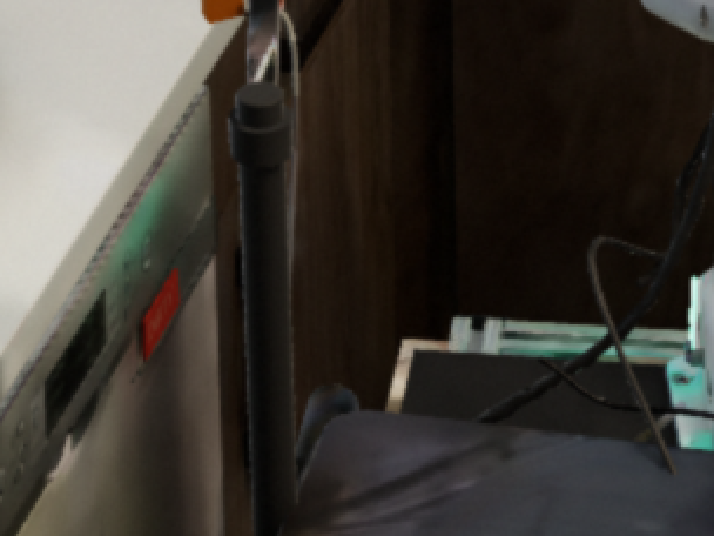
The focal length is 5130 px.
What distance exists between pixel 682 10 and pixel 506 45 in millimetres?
1023

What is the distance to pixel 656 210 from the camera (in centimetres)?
454.1

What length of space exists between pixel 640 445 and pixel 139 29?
0.679 meters

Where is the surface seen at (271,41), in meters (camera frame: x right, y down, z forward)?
(-0.055, -0.146, 3.308)

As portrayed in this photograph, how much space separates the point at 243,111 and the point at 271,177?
0.165 feet

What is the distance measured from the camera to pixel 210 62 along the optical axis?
394.5 cm

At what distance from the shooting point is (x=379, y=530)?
337.0 cm

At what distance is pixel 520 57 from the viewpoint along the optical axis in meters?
4.495

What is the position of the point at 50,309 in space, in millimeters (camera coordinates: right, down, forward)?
(-219, 29, 3674)

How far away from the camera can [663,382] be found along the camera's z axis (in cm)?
366.9

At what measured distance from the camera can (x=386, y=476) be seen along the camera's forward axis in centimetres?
341.9

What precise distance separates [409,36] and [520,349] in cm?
85.3

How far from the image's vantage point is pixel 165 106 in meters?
3.856

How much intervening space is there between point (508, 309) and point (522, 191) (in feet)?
0.435

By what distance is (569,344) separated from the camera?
12.263 feet

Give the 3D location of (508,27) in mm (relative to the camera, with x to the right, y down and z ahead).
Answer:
(132, -211, 4480)

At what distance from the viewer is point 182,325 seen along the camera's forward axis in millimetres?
3998
